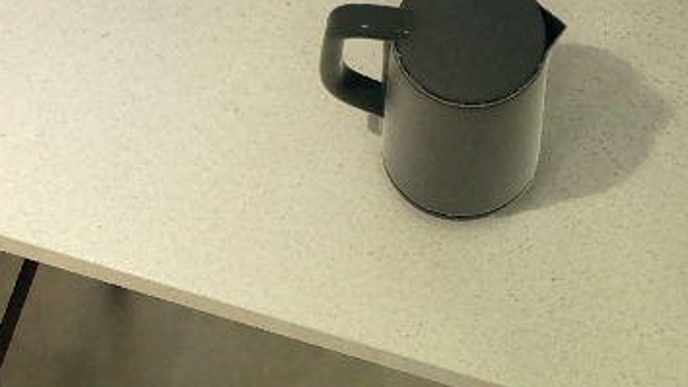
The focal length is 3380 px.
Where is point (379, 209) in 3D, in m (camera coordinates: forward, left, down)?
(2.941, -0.031, 0.014)

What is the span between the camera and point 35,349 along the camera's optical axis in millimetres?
3758

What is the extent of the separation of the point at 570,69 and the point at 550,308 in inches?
8.99

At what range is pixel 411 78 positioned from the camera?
2732 millimetres

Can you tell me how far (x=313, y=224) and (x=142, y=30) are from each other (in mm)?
242

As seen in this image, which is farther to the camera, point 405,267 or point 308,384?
point 308,384

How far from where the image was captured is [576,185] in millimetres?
2951

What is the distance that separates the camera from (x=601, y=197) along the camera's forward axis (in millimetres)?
2947

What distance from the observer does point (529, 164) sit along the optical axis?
114.06 inches

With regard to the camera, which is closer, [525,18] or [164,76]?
[525,18]

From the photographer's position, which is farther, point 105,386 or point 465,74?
point 105,386

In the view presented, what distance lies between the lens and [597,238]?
2.93 metres

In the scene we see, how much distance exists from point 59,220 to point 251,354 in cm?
84.9

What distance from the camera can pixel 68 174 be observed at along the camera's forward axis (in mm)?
2953

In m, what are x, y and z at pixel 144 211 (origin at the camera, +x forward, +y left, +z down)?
(2.939, 0.173, 0.015)

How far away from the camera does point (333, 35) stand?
276.0 centimetres

